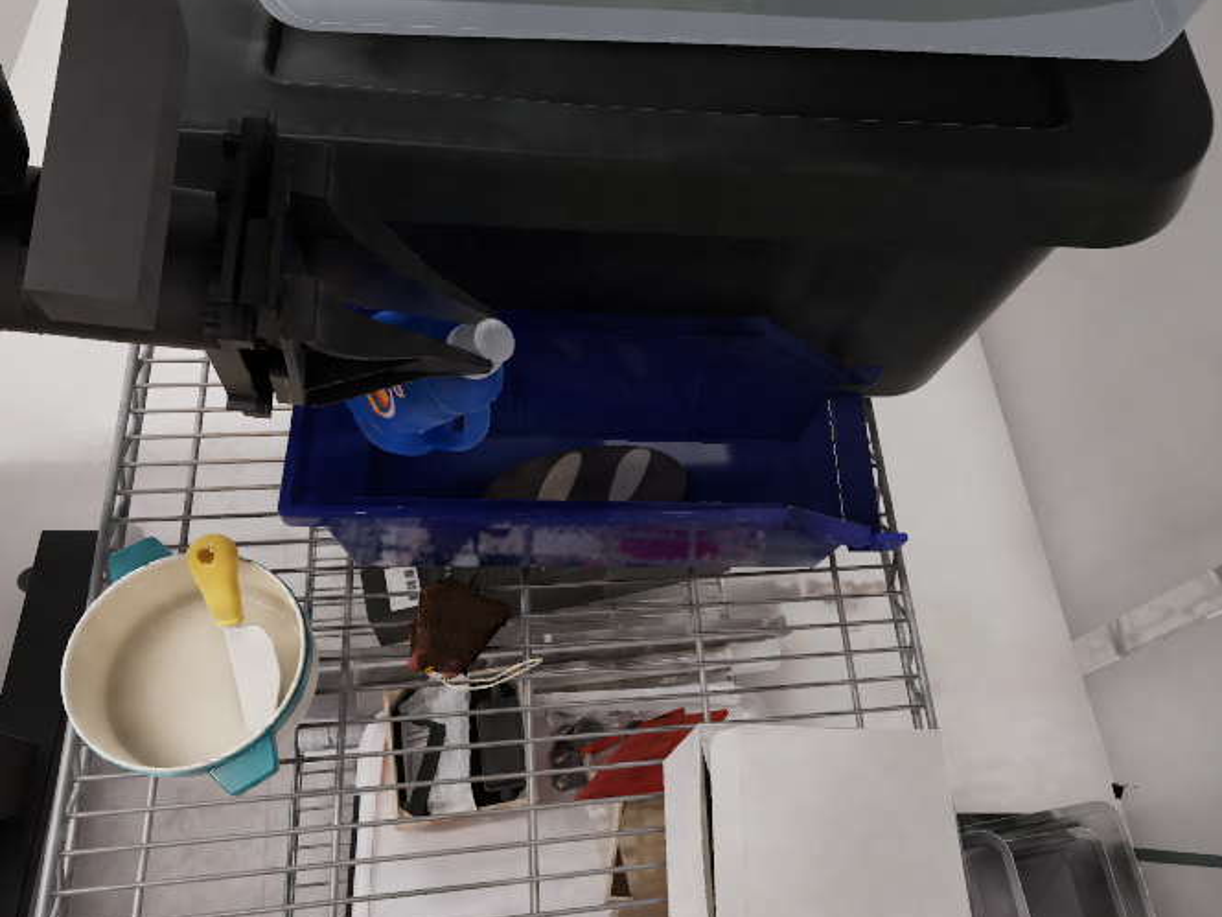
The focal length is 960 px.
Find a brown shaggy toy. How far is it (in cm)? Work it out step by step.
Position in the image: (442, 614)
Opposite edges: (408, 668), (509, 607)
Apparent size = √((509 − 408)² + (668 − 607)²) = 118 px
Actual size ≈ 7.7 cm
Distance = focal length × actual size ÷ apparent size = 960 × 7.7 ÷ 118 = 62.6 cm
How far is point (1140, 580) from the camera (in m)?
1.327
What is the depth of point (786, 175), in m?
0.447
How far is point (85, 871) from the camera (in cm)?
115.6
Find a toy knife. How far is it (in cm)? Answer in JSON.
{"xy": [245, 654], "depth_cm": 56.4}
